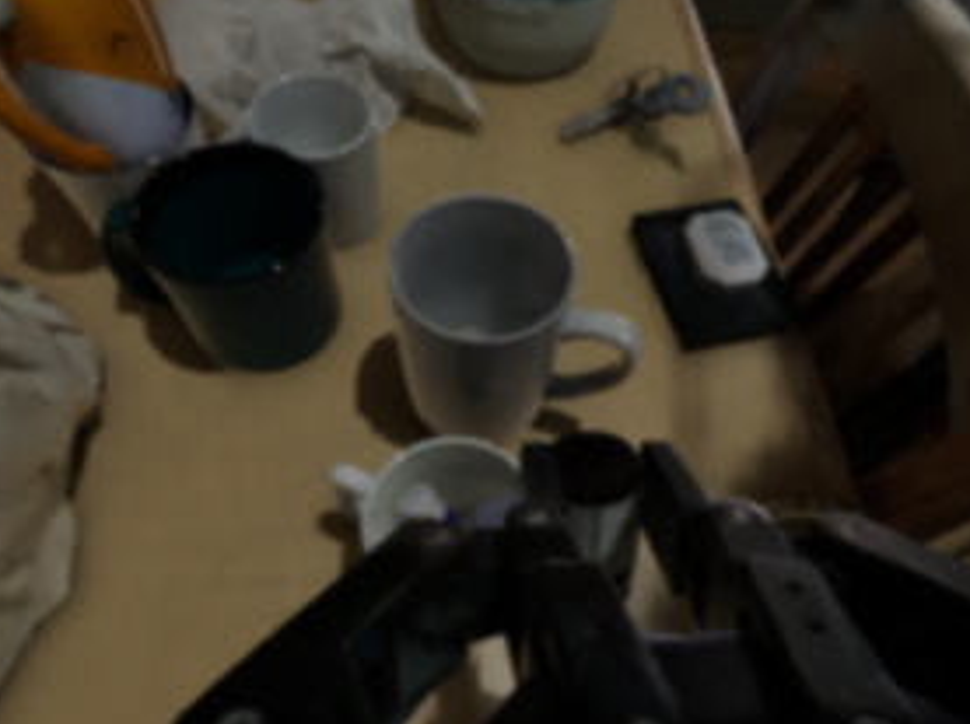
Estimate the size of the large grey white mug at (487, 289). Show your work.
True size: about 12.0 cm
Opposite edges: (444, 199), (542, 401)
Apparent size = sqrt((542 - 444)^2 + (401 - 199)^2) = 225 px
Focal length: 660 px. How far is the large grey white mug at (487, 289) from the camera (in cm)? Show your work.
Depth = focal length * true size / apparent size = 660 * 12.0 / 225 = 35.2 cm
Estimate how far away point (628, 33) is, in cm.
59.7
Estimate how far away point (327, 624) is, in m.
0.095
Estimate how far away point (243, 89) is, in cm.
47.5
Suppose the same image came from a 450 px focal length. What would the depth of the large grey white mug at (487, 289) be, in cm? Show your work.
Depth = focal length * true size / apparent size = 450 * 12.0 / 225 = 24.0 cm
